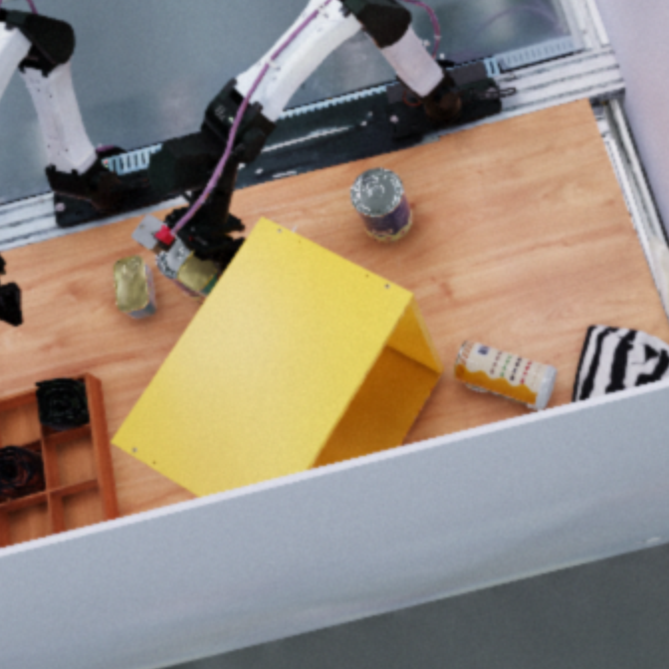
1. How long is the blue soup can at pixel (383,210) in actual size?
Approximately 13 centimetres.
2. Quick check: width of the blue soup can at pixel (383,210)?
Approximately 8 centimetres.
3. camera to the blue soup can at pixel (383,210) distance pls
Approximately 161 centimetres.
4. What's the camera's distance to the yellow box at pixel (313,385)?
Approximately 127 centimetres.
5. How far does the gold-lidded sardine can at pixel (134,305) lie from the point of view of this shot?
Approximately 167 centimetres.
